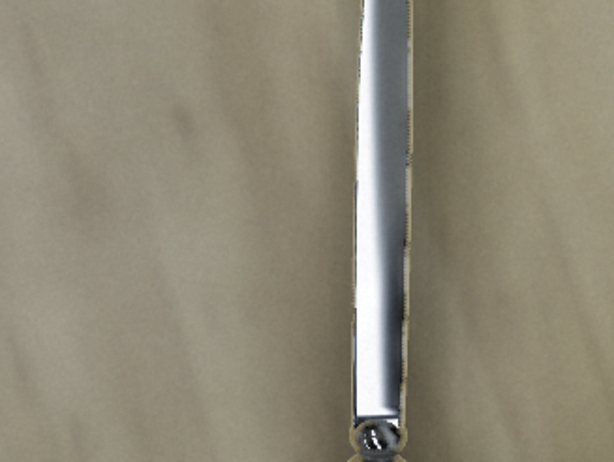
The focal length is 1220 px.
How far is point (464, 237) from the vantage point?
0.463 ft

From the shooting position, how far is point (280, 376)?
0.468ft

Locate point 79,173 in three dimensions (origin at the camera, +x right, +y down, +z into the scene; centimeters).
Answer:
(-2.6, -0.7, 14.1)

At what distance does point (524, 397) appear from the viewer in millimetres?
142

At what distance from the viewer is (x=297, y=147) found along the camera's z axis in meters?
0.141

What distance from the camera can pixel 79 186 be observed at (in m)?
0.141

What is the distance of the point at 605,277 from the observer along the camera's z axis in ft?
0.464

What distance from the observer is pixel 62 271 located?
0.142 metres

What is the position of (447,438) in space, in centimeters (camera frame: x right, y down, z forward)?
(1.7, 2.4, 14.3)

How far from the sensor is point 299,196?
0.463 ft

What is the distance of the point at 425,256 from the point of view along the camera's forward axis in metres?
0.141
